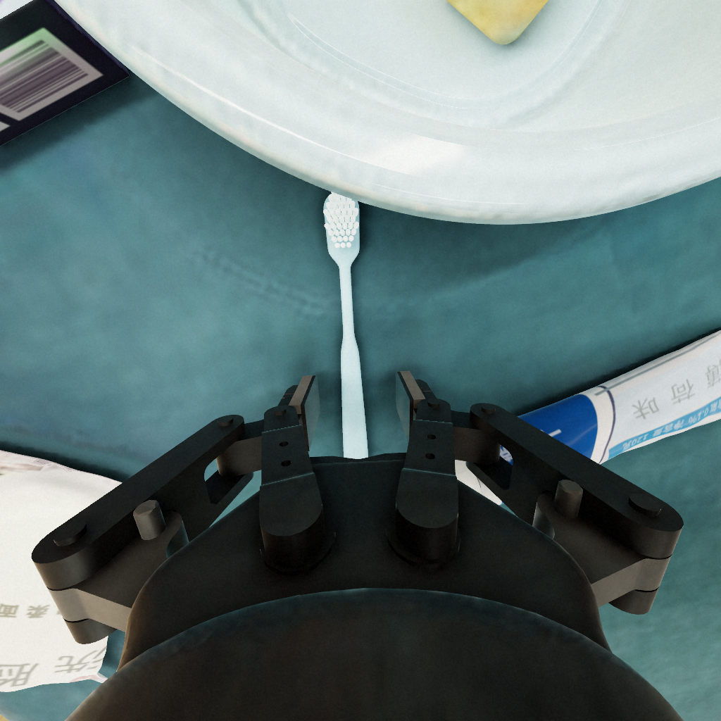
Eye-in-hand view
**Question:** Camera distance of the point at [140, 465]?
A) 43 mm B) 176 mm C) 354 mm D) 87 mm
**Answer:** B)

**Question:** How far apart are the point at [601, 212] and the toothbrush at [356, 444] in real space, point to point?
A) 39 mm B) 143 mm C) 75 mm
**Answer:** B)

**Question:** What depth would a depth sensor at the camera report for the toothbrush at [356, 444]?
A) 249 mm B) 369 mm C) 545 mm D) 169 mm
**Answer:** D)

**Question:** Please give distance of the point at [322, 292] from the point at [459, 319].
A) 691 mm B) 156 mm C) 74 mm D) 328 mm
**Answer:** C)

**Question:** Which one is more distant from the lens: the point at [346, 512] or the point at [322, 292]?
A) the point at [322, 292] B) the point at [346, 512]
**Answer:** A)

